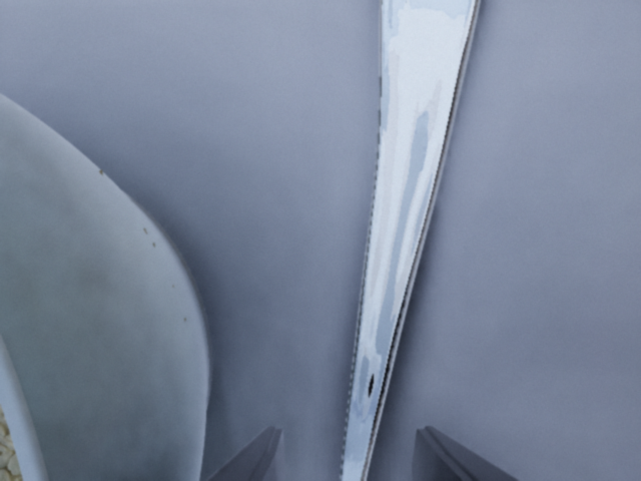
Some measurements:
> Out of the surface at (72, 273) and the silver spoon seen at (398, 207), which one is the farther away? Reply in plain English.
The silver spoon seen at (398, 207) is farther.
> Give an estimate of the distance between the silver spoon seen at (398, 207) and the surface at (72, 273). Reply in plain English.
I'd say 2.4 in.
> Does the surface at (11, 394) sit beyond the 1.9 in mark from the camera?
yes
> How far is the surface at (516, 387) from me, looking through this camera? Reply in plain English.
Its depth is about 4.9 in.
